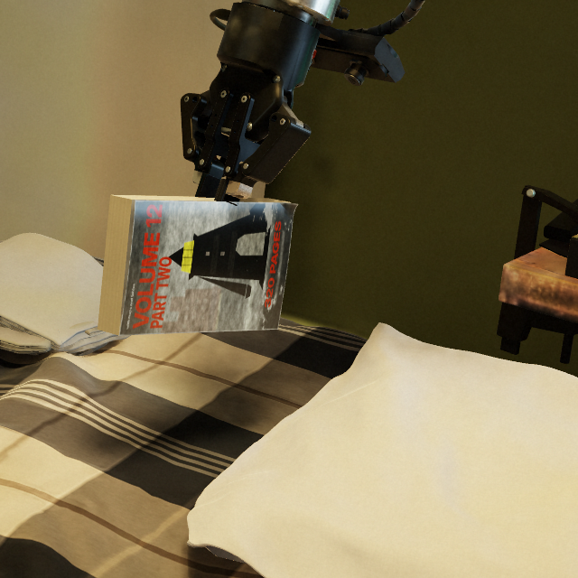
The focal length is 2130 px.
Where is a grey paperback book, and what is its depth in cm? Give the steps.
Location: (241, 262)
Edge pixels: (196, 332), (199, 197)
Apparent span = √((199 − 196)² + (332 − 197)²) = 135 px
Actual span ≈ 10.9 cm
Depth = focal length × actual span ÷ apparent span = 2130 × 10.9 ÷ 135 = 172.0 cm
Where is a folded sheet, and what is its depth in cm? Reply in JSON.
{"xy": [7, 340], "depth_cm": 188.7}
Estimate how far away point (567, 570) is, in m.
1.46
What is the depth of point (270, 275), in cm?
174.2
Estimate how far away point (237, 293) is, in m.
1.72
